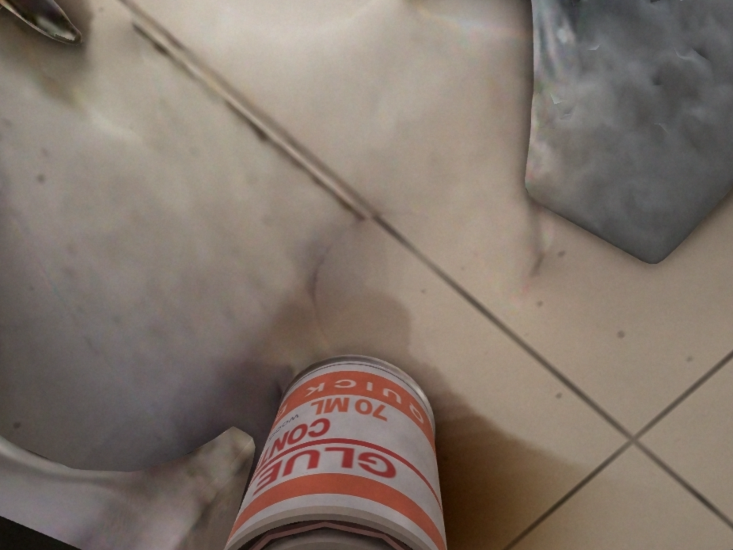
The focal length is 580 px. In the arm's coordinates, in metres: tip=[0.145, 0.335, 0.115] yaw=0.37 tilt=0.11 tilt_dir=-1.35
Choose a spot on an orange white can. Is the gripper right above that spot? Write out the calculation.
Orange white can: at (385, 437)
Where the gripper would land: (397, 262)
Gap right in the picture ~ -0.003 m
Gap up in the picture ~ -0.045 m
Picture right, in the arm's axes = (cos(yaw), sin(yaw)) = (cos(0.37), sin(0.37)) = (0.932, 0.362)
Picture up, in the arm's axes = (-sin(yaw), cos(yaw)) = (-0.362, 0.932)
Move = gap right * picture right + gap up * picture up = -0.003 * (0.932, 0.362) + (-0.045) * (-0.362, 0.932) = (0.013, -0.043) m
Target = tip + move = (0.145, 0.335) + (0.013, -0.043) = (0.158, 0.292) m
Length of the move = sqrt(0.013**2 + (-0.043)**2) = 0.045 m
Lined up (within 0.02 m)? 0.045 >= 0.02, so no
